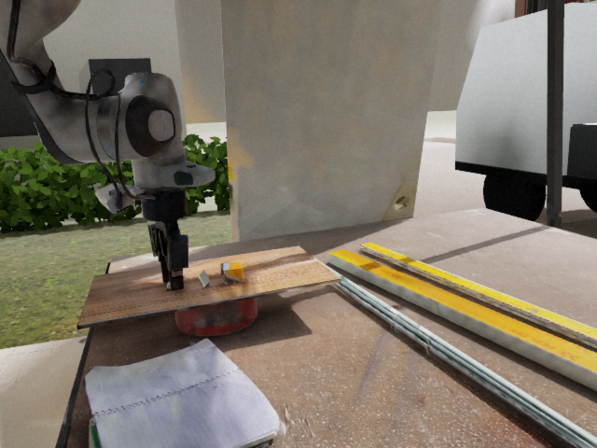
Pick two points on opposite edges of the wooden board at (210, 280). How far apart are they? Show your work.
Physical size ≈ 42.3 cm
Edges: (84, 303), (317, 261)
Size in pixels = √((317 - 84)² + (303 - 261)²) = 237 px
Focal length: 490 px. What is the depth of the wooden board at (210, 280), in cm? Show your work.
Depth = focal length × physical size / size in pixels = 490 × 42.3 / 237 = 87.5 cm
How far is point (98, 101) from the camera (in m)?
0.69
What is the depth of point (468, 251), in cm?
124.8
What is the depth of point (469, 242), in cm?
132.8
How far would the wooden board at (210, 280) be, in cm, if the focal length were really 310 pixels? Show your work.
Depth = focal length × physical size / size in pixels = 310 × 42.3 / 237 = 55.3 cm
